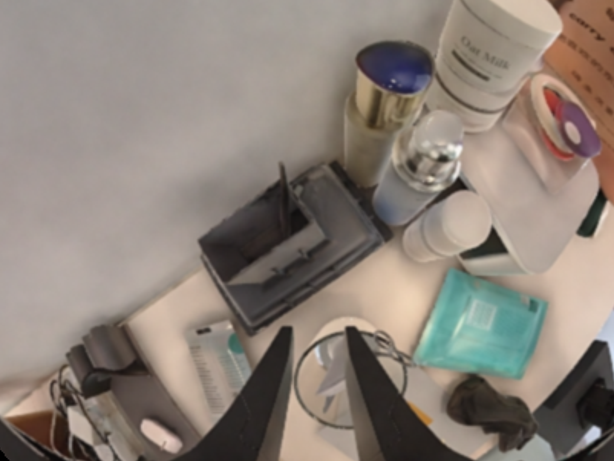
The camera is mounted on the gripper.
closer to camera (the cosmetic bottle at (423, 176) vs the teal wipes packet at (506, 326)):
the cosmetic bottle
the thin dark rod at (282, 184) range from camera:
13.8 centimeters
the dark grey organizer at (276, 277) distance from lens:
21.9 centimeters
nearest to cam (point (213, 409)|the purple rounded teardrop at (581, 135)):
the purple rounded teardrop at (581, 135)
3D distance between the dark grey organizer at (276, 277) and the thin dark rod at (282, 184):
10.3 centimeters
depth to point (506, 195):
16.0 centimeters
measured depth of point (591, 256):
22.3 centimeters
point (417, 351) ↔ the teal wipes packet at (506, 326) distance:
10.3 centimeters
